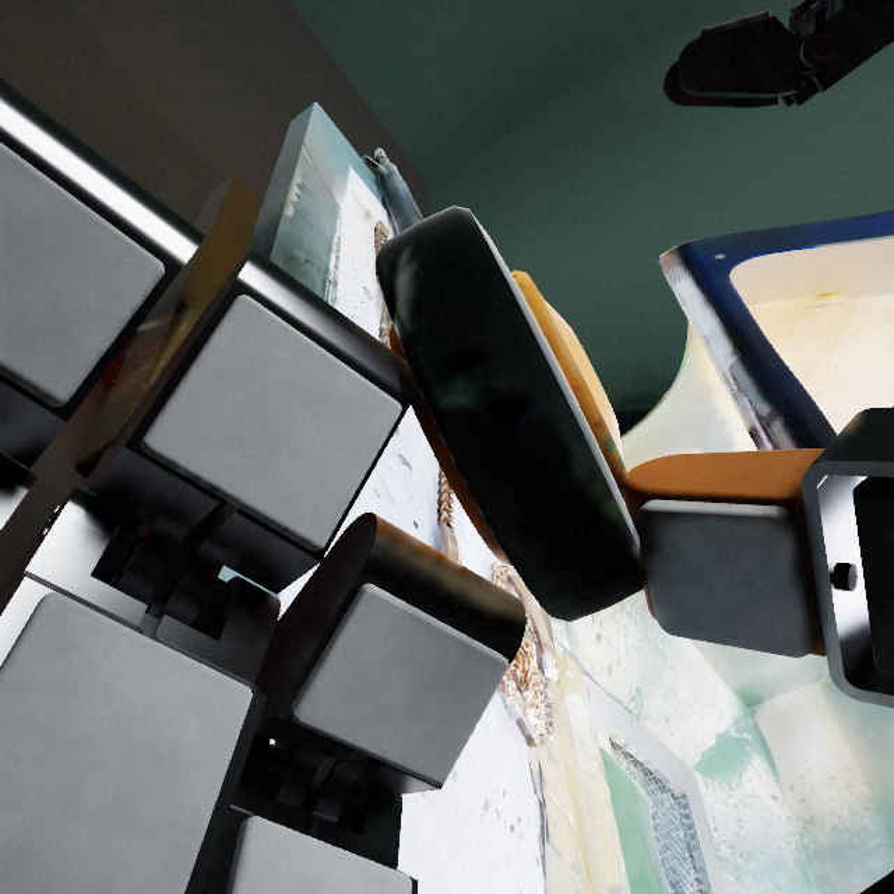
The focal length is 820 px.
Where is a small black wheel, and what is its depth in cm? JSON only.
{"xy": [507, 451], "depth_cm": 10.9}
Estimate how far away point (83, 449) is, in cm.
77.2
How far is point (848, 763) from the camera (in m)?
0.65
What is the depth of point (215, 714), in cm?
9.2
